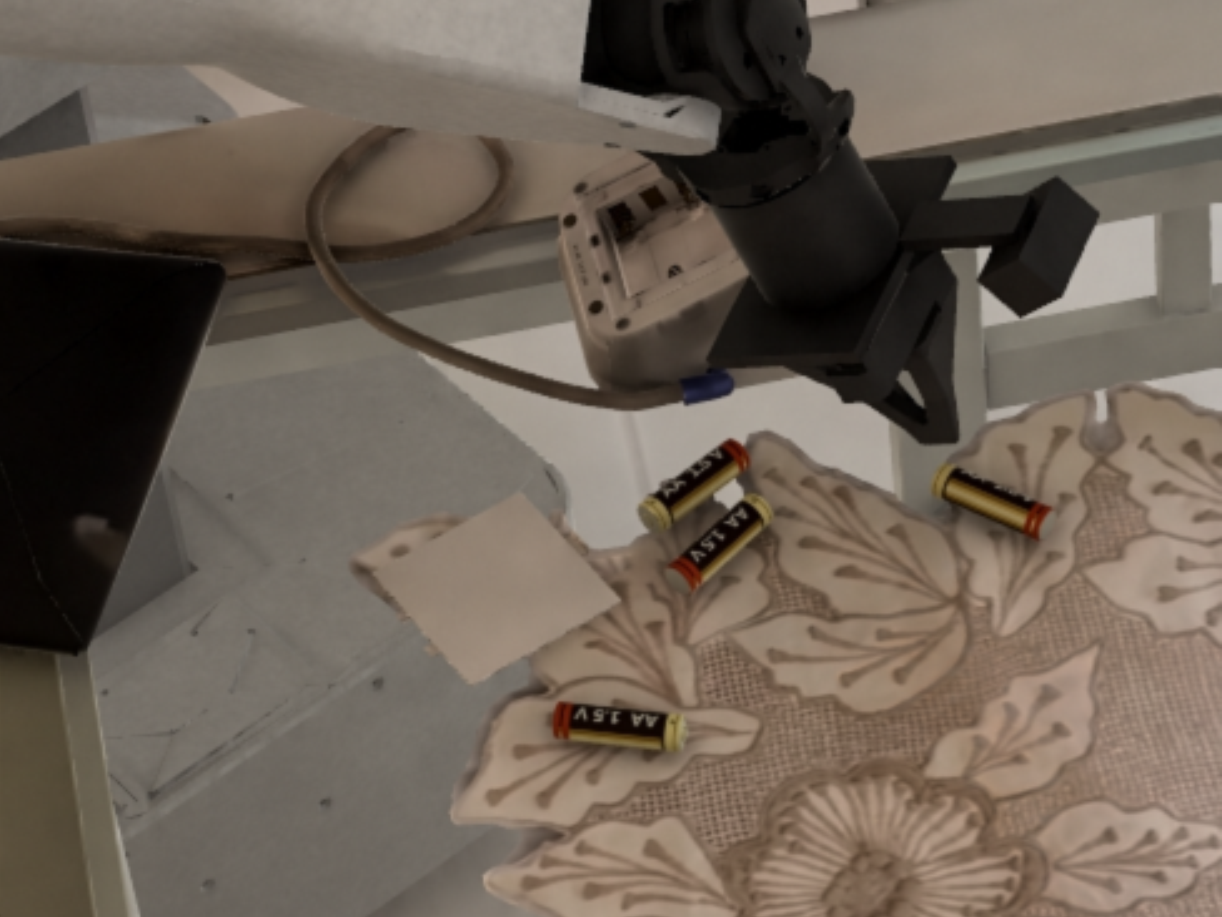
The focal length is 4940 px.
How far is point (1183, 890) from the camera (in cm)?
178.2
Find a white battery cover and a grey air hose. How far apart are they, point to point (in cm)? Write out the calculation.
White battery cover: at (519, 605), depth ≈ 190.5 cm
Grey air hose: at (431, 347), depth ≈ 200.5 cm
Difference in the image plane ≈ 10.5 cm
Depth difference = 200.5 - 190.5 = 10.0 cm
Straight-line distance = √(difference in the image plane² + depth difference²) = √(10.5² + 10.0²) = 14.5 cm
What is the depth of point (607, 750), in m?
1.854
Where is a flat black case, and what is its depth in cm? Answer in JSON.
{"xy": [81, 374], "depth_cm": 199.7}
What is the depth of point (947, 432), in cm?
187.8
